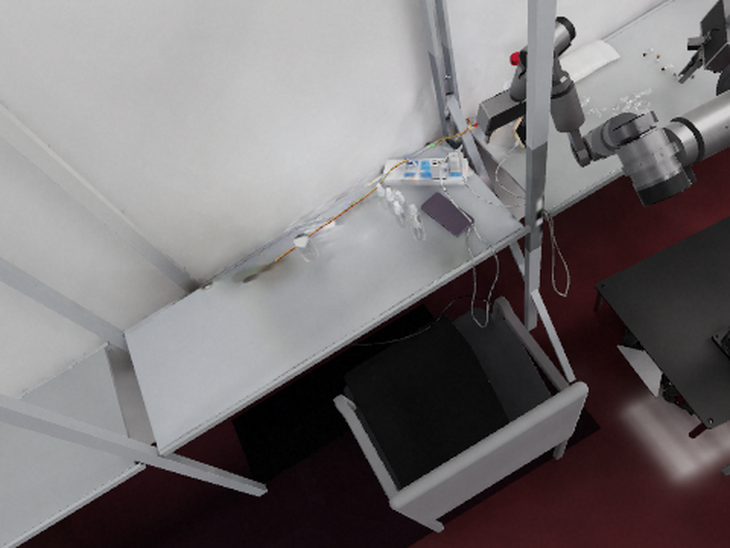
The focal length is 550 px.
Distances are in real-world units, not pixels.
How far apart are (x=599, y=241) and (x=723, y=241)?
486mm

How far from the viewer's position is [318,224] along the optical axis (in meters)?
1.605

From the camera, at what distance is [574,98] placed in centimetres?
111.1

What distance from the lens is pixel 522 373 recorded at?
1545 mm

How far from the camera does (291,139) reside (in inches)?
54.76

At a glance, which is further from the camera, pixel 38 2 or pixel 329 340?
pixel 329 340

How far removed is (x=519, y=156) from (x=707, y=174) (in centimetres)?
111.3

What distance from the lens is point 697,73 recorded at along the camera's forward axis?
1.523m

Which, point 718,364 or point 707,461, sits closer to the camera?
point 718,364

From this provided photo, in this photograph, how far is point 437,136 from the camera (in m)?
1.654

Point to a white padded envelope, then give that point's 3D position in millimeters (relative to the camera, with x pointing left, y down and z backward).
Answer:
(587,64), at (-639, -602, -1606)

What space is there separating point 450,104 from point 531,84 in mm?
510

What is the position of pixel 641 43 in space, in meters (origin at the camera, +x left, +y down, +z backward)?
(-0.796, -0.667, -1.618)

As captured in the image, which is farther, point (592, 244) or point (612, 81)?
point (592, 244)

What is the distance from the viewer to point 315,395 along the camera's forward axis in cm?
214.2

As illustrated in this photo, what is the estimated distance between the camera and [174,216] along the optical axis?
1394 mm

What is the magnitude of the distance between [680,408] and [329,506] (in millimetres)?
1222

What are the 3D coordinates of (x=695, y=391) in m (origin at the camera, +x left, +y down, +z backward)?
(-0.904, 0.323, -1.538)

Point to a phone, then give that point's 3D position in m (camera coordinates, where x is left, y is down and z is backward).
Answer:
[437,201], at (-0.198, -0.200, -1.531)
